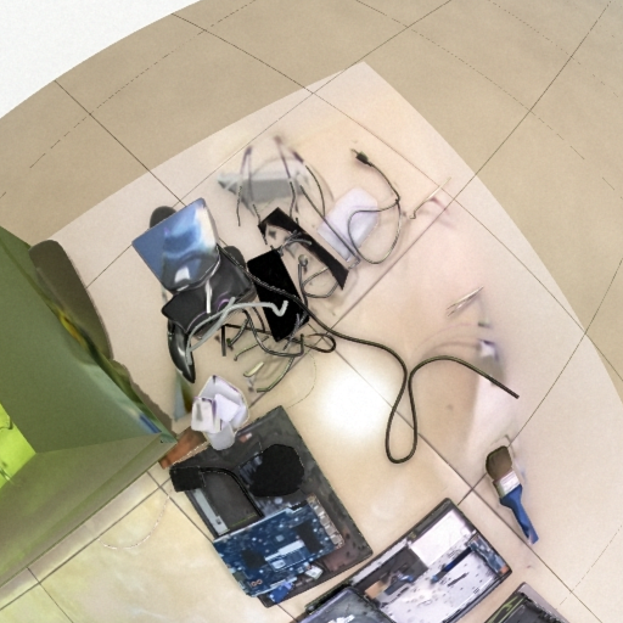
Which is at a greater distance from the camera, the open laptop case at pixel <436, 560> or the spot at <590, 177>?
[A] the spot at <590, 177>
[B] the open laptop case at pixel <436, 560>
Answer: A
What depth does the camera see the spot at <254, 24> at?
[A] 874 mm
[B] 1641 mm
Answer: A
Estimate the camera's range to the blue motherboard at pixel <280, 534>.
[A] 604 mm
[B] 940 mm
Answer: A
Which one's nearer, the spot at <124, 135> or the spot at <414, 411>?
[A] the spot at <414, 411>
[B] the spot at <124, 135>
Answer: A
